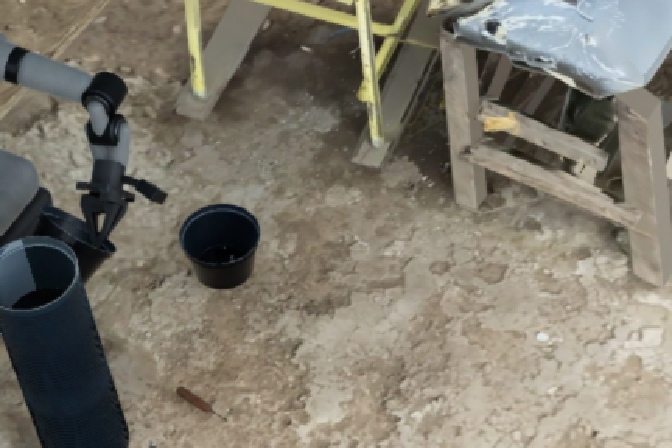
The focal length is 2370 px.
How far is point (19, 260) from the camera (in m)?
3.685
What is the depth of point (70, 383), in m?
3.722
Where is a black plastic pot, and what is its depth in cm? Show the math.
Pixel: (232, 232)
Opposite edges: (219, 204), (219, 288)
Size in the image = 288 − 204 = 84 px
True size ≈ 15.7 cm
Depth = focal length × true size ÷ size in the image = 2370 × 15.7 ÷ 84 = 443.0 cm
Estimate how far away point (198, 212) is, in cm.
430.8
